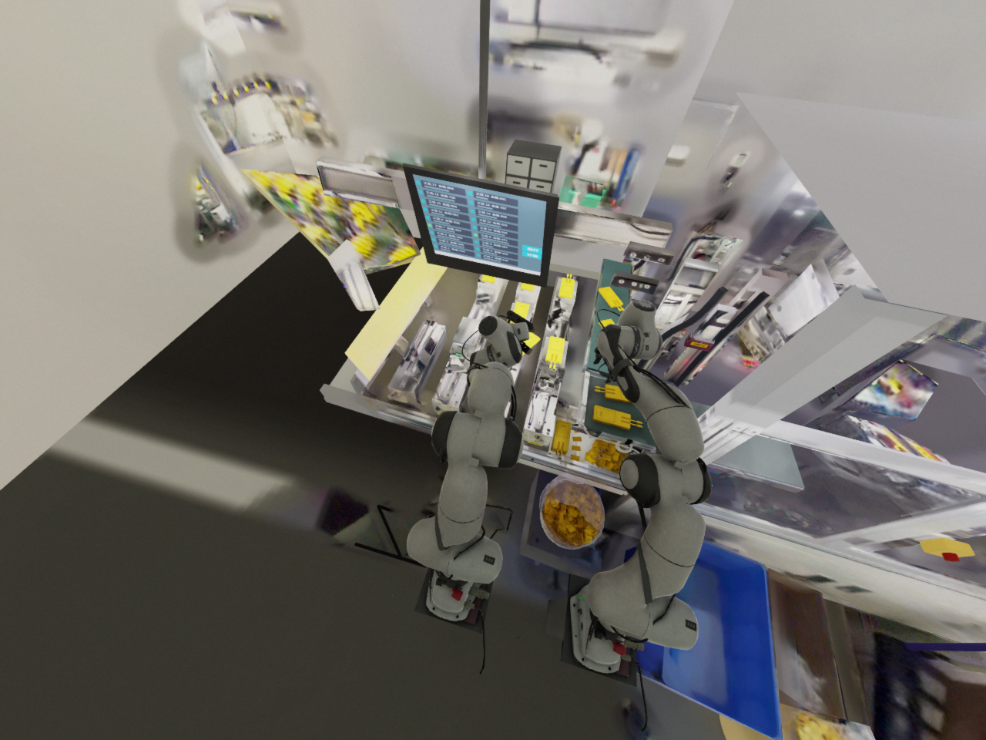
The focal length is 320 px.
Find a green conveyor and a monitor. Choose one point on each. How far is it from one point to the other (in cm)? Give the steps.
Green conveyor: at (617, 405), depth ≈ 131.0 cm
Monitor: at (498, 186), depth ≈ 120.2 cm
Difference in the image plane ≈ 96.1 cm
Depth difference = 131.0 − 120.2 = 10.8 cm
Distance = √(difference in the image plane² + depth difference²) = √(96.1² + 10.8²) = 96.7 cm
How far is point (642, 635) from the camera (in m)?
0.75
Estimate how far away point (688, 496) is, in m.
0.75
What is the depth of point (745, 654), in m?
1.19
